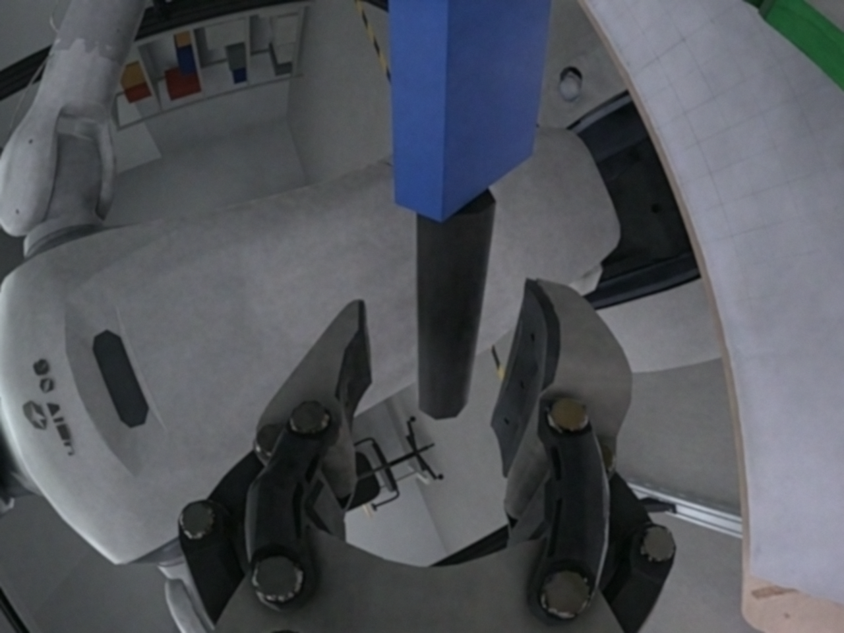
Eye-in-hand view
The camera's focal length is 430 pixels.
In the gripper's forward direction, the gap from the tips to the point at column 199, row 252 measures 135 millimeters.
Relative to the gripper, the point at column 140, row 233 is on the left.
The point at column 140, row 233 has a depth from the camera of 275 millimeters.
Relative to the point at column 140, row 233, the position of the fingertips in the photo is lower.
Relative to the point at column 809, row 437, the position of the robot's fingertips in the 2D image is higher.
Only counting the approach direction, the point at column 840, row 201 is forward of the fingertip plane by 54 millimeters.
